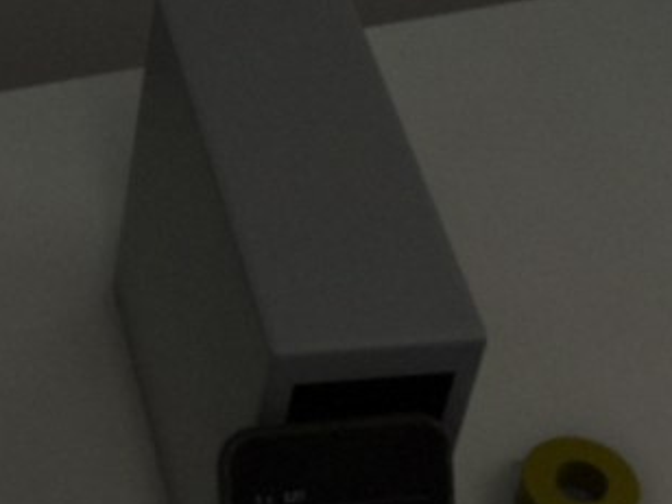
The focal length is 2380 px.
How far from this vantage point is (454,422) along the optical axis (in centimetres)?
81.0

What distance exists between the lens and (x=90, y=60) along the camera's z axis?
2.224m

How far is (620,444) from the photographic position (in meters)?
0.977

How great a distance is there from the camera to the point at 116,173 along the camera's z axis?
3.428 ft

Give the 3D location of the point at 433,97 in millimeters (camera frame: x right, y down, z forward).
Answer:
(46, -73, 1121)

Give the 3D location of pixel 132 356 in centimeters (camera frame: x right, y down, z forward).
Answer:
(-8.2, 4.2, 96.2)

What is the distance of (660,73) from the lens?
1165mm

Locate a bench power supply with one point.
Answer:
(247, 262)

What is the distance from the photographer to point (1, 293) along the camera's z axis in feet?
3.217

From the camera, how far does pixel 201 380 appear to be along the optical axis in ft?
2.795

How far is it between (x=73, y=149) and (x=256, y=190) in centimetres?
25.1

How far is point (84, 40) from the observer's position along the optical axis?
2.203 meters

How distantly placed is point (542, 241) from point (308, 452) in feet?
1.003

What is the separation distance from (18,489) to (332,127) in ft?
0.618
